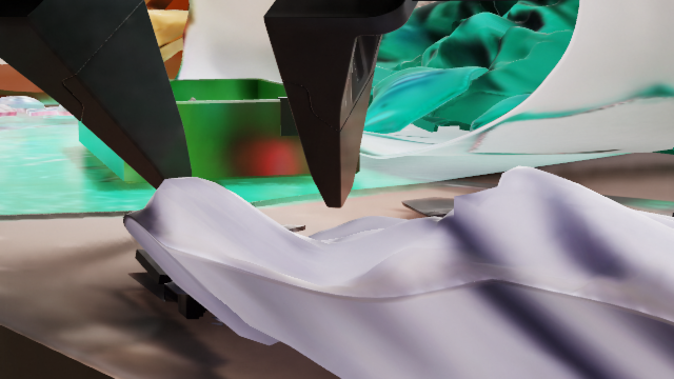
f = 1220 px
Pixel (237, 200) has a depth from the camera of 21.7 centimeters.
The depth of pixel (114, 163) exceeds that of pixel (18, 12) by 15.3 centimeters.
The camera is separated from pixel (494, 75) by 56.4 centimeters.
